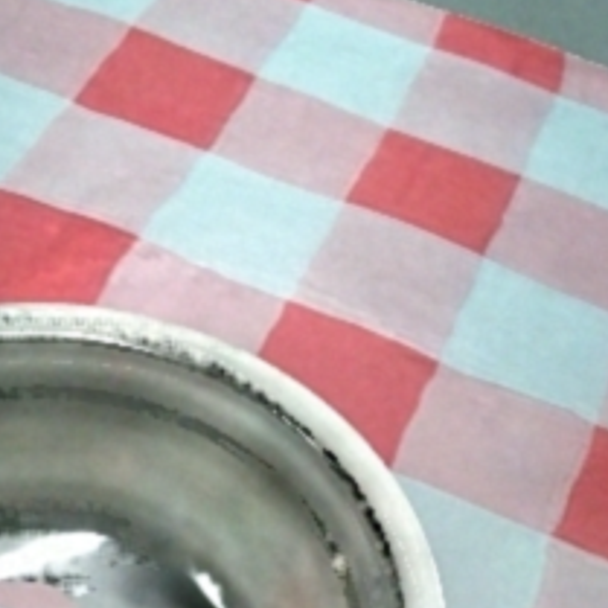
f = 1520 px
Query: Find out if point (x=484, y=560) is farther than 10 centimetres from the camera
a: Yes
b: No
Result: a: Yes
Query: What's the difference between how far point (x=429, y=80) is and how far point (x=306, y=513) is from the camera?
a: 16.2 centimetres
b: 9.1 centimetres
Result: a: 16.2 centimetres
Query: What distance is point (x=269, y=176) from the camera at?
a: 416.9 centimetres
b: 192.6 centimetres
c: 41.1 centimetres
d: 89.0 centimetres
Result: c: 41.1 centimetres
